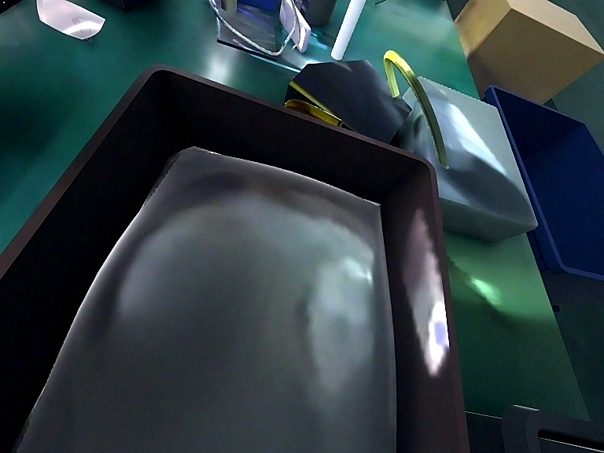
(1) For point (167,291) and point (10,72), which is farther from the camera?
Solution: Point (10,72) is further.
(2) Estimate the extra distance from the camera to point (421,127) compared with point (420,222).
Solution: Point (421,127) is 6.9 inches farther back.
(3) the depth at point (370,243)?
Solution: Its depth is about 9.8 inches.
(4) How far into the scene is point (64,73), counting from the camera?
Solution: 14.7 inches.
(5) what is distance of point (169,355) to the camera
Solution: Approximately 6.0 inches.
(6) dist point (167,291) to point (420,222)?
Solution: I get 9.9 inches.
